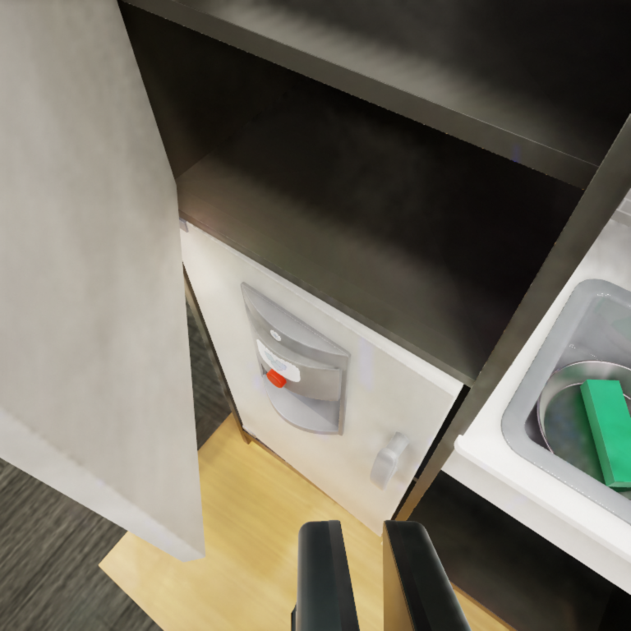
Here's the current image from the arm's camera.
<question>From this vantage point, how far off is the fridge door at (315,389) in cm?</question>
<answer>42.3</answer>
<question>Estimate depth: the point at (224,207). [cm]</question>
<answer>39.4</answer>
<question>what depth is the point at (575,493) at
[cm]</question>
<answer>34.6</answer>
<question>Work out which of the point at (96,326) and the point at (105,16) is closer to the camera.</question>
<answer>point at (96,326)</answer>
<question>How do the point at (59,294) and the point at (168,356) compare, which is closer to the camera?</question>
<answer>point at (59,294)</answer>
